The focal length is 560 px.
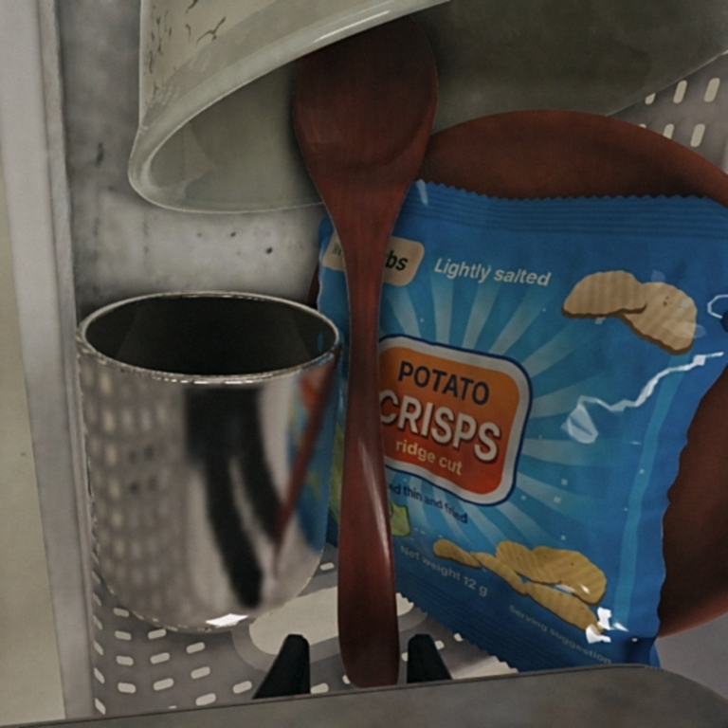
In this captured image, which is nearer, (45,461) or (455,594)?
(45,461)

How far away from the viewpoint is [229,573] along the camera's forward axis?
0.137 metres

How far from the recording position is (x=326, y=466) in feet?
0.493

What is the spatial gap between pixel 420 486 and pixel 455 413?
0.024m

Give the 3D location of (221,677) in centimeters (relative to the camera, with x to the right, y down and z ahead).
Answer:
(-3.8, 8.4, 14.9)

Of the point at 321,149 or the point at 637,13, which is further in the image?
the point at 321,149

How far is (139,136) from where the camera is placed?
0.286 ft

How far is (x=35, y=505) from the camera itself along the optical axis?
17.9 cm

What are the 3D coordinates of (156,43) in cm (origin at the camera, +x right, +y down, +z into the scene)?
(-3.2, -4.9, 8.6)

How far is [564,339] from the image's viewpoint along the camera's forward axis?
0.124m

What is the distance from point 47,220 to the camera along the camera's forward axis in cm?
7.2

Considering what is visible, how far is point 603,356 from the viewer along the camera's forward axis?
11.8 centimetres

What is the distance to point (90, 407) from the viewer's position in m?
0.128

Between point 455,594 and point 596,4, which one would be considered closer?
point 596,4

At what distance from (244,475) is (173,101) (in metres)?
0.080

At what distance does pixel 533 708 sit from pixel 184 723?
0.016 metres

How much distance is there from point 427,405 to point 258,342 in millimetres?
64
